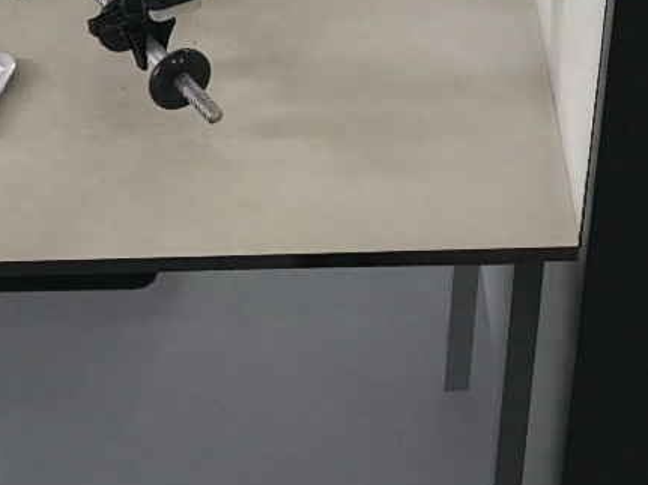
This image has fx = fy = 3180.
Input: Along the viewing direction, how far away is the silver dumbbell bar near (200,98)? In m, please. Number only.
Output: 4.26
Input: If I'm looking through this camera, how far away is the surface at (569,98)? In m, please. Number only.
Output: 4.28
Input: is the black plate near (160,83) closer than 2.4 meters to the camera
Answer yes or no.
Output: no
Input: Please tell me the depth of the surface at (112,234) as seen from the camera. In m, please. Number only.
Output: 4.17
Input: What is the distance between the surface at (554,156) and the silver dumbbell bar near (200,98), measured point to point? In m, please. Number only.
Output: 0.49
